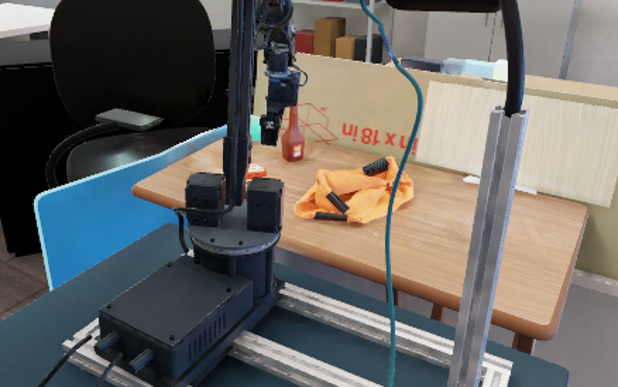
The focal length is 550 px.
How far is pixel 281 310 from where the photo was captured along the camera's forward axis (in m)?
0.623

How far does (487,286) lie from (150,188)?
0.624 m

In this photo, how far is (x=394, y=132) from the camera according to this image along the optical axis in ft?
3.286

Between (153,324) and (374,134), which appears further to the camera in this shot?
(374,134)

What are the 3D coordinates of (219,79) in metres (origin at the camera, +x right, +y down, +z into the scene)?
(-0.337, -0.427, 2.052)

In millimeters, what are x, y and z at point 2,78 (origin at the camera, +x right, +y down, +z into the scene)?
(-990, -371, 1743)

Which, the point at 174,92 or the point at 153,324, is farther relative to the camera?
the point at 174,92

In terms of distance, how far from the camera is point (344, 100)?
103.3 centimetres

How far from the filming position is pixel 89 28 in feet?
5.163

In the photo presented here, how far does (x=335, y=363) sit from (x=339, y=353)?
14mm

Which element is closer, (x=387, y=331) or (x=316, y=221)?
(x=387, y=331)

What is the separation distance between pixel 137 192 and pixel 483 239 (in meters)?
0.636

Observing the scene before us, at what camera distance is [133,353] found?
490 mm

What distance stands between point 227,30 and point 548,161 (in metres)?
1.794

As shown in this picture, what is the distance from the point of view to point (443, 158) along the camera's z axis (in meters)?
0.968

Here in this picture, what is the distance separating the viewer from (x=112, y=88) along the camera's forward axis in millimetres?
1654

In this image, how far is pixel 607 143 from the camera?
0.835 meters
